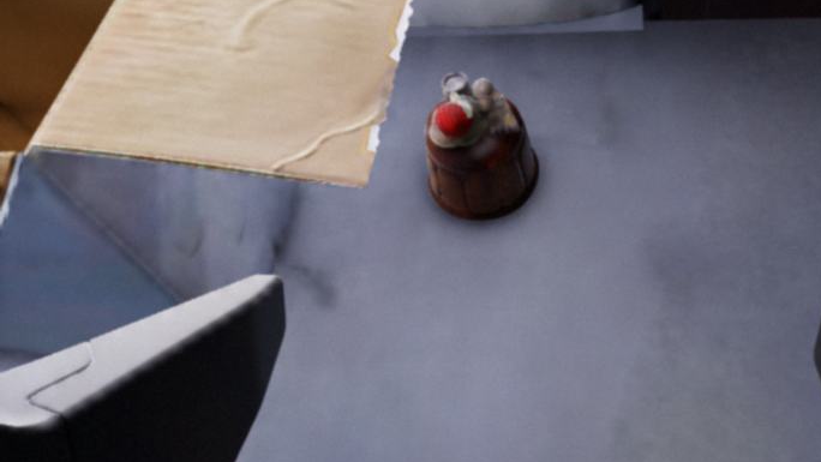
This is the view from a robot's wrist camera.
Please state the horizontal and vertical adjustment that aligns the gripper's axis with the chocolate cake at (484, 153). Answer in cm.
left: 1.5 centimetres, then down: 3.7 centimetres
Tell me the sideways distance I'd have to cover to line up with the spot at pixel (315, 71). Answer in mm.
left: 72 millimetres
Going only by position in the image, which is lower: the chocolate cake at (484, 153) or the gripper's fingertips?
the gripper's fingertips
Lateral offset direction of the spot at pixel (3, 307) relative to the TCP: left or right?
left
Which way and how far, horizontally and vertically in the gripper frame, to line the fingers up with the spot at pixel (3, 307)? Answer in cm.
left: 23.7 centimetres, then down: 9.8 centimetres
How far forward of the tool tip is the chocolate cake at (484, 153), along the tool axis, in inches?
9.2 inches
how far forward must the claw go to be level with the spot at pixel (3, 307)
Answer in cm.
17.4 centimetres
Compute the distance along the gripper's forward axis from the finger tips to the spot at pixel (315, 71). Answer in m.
0.140 metres
